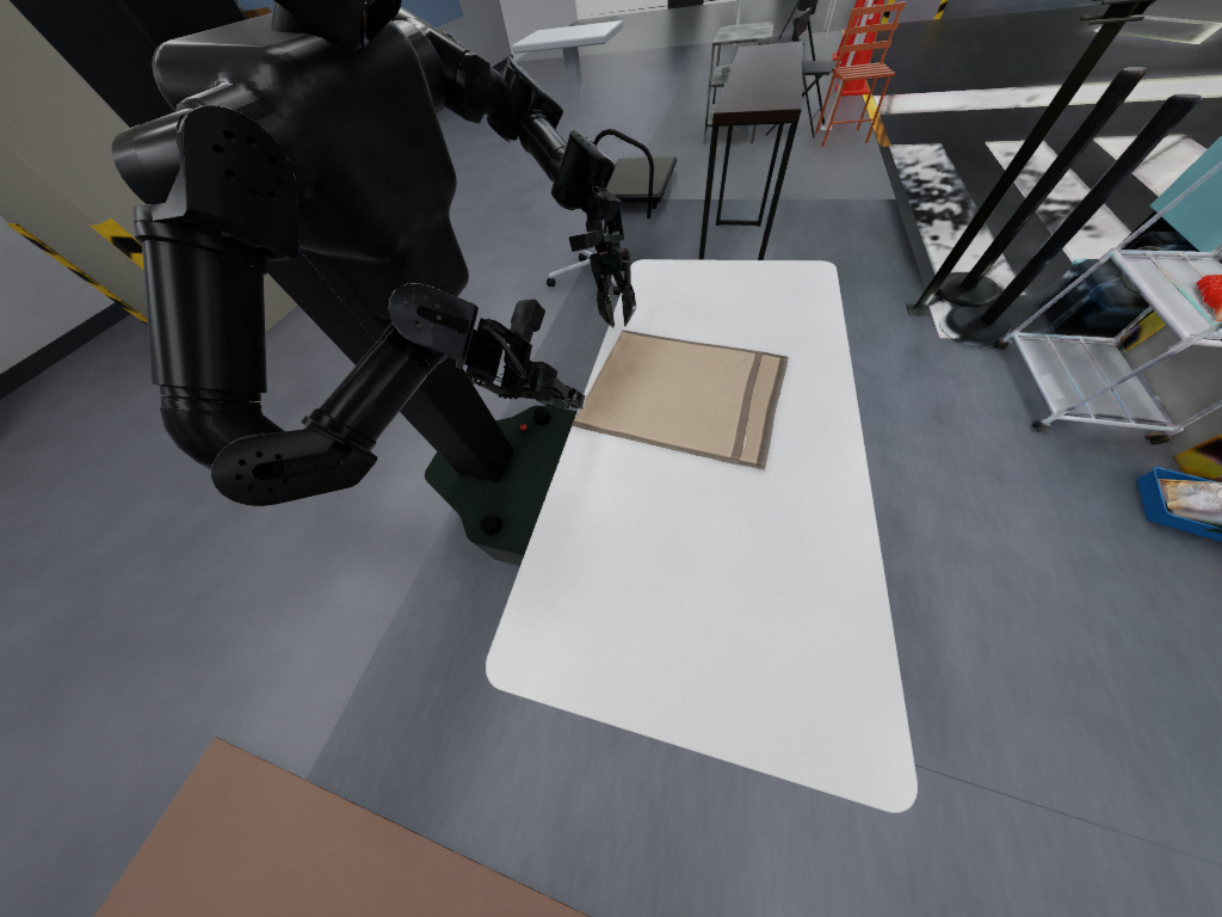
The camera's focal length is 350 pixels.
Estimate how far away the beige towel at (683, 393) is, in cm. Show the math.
Physical span ≈ 40.9 cm
Endpoints: (598, 375), (774, 413)
Span in the image = √((774 − 598)² + (413 − 375)²) = 180 px
Distance = focal length × physical span / span in the image = 350 × 40.9 / 180 = 79.5 cm
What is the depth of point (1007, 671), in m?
1.101
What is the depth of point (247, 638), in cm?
139.7
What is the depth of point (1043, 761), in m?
0.986
